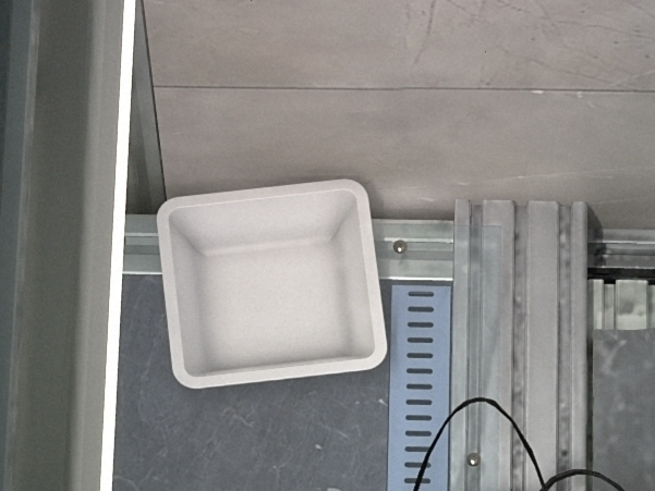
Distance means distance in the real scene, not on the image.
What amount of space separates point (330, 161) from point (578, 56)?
0.769 ft

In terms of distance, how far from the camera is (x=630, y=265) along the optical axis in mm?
2976

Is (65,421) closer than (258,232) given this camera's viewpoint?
Yes

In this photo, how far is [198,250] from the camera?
9.602 feet

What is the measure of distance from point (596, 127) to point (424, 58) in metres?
0.152

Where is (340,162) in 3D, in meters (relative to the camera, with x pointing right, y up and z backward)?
(0.009, 0.055, -2.898)

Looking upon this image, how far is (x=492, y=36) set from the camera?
2.710 meters

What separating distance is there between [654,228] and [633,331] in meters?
0.105

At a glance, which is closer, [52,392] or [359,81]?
[52,392]

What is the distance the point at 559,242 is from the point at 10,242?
3.552 ft

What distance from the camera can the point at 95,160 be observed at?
1.955 meters

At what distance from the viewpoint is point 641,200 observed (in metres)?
2.943

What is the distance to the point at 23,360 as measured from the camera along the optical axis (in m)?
1.936

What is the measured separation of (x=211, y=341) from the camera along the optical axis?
290.3 cm

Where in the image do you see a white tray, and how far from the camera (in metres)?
[229, 298], 2.915 metres

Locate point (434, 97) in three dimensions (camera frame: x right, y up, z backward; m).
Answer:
(0.069, 0.095, -2.797)

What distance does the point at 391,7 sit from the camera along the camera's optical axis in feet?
8.776

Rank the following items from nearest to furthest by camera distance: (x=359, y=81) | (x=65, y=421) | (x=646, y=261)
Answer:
(x=65, y=421) → (x=359, y=81) → (x=646, y=261)
